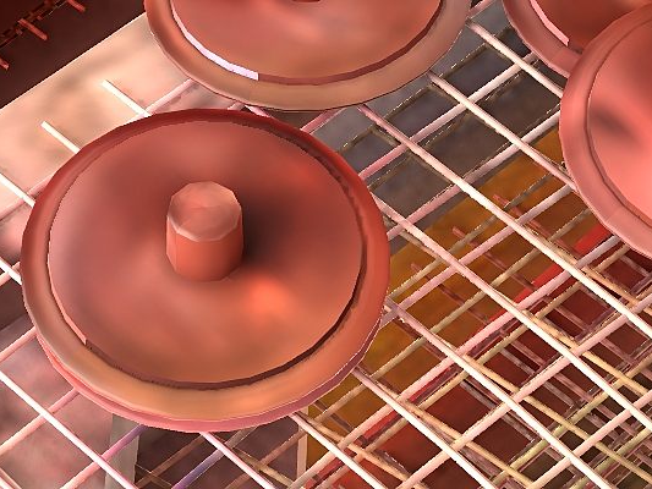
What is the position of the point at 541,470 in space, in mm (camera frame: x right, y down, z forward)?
(62, 64, 812)

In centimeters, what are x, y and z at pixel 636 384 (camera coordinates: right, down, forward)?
(6.7, 3.0, 61.5)

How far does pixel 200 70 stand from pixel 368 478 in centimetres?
10.7

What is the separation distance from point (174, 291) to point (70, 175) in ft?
0.112

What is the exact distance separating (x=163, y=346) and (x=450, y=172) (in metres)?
0.087

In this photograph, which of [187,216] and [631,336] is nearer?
[187,216]

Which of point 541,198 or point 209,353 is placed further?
point 541,198

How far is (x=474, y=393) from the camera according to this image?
29.85 inches

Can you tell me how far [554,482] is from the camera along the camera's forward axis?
809 millimetres

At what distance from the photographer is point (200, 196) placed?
1.742 feet

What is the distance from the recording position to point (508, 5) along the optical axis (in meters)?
0.610

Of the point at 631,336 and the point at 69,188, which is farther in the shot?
the point at 631,336

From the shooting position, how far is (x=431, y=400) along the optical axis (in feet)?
2.021

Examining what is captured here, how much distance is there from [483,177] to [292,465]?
9.3 cm

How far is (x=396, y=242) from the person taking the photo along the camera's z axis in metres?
0.672

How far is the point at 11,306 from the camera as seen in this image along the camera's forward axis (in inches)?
22.98

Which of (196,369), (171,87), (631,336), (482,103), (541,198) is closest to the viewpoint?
(196,369)

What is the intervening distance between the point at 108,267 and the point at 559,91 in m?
0.116

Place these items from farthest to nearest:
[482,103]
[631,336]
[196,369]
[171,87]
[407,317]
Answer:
1. [631,336]
2. [482,103]
3. [171,87]
4. [407,317]
5. [196,369]

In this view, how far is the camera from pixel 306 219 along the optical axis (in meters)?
0.546

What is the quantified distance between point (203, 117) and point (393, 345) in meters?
0.155

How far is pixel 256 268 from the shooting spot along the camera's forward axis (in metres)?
0.540

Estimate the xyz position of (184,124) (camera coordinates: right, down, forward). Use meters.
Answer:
(-0.028, -0.024, 0.557)
